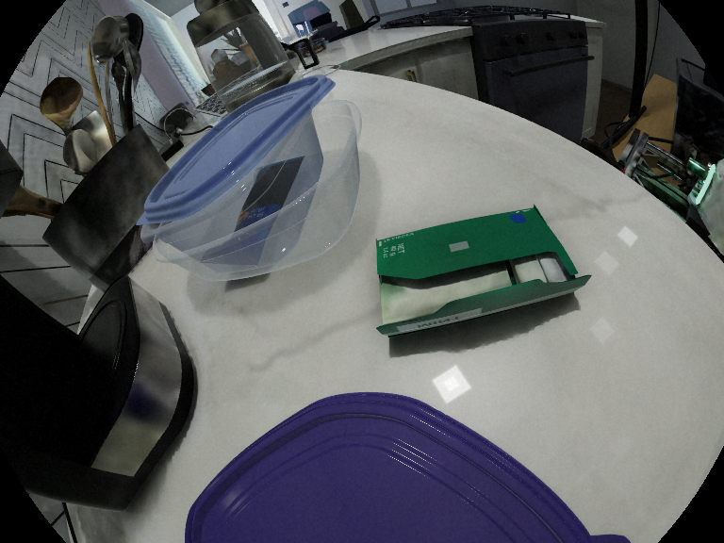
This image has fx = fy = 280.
| the stove grates at (491, 12) distance to camera | 641 mm. |
| farther one between the grey utensil at (74, 148) and the clear lunch box at (325, 202) | The grey utensil. |
| closer one (the surface at (417, 207), the surface at (117, 256)) | The surface at (417, 207). |
| the surface at (152, 343) depth (from camera) | 120 mm. |
| distance from camera to the surface at (508, 283) | 113 mm. |
| the surface at (175, 404) camera range | 118 mm. |
